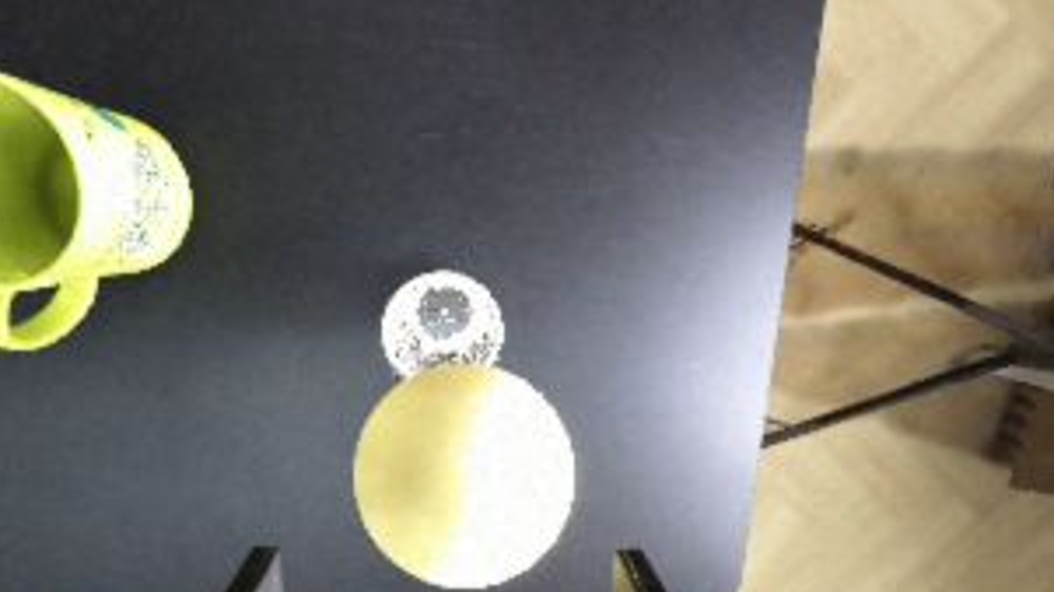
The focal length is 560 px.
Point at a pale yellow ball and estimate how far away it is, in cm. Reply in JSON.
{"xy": [442, 492], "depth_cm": 15.8}
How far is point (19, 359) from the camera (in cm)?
33.8
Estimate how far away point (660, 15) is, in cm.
29.2
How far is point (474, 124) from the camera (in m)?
0.305
